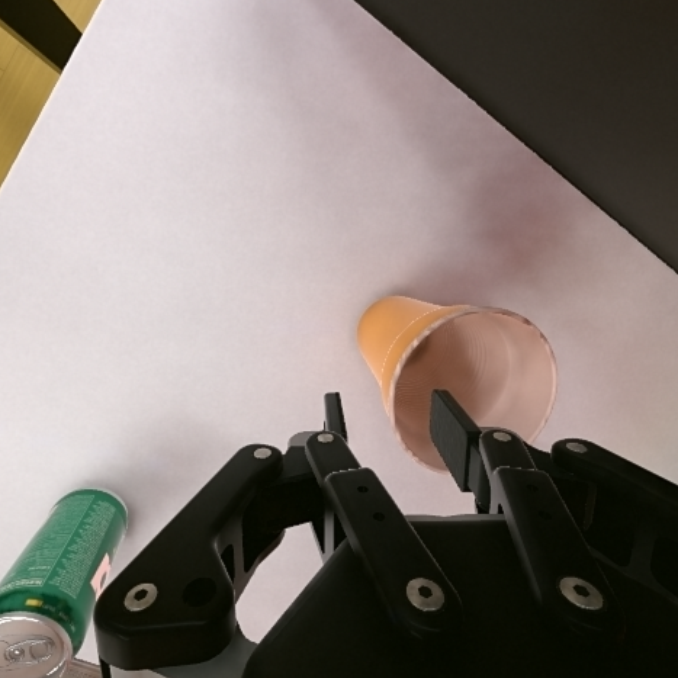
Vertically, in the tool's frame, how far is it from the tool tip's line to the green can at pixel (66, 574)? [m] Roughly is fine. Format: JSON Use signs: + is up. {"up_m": -0.11}
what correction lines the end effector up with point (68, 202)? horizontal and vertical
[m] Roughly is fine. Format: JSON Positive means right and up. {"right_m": -0.18, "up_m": 0.09}
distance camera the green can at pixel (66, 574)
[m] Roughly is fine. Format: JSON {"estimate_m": 0.22}
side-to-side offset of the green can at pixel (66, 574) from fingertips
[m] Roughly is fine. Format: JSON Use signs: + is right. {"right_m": -0.17}
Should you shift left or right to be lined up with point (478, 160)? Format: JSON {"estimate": "right"}
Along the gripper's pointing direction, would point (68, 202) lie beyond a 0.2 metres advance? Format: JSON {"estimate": false}
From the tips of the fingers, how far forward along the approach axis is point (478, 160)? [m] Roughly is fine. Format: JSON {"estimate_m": 0.15}
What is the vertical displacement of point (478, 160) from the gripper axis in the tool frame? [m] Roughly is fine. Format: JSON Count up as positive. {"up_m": 0.12}
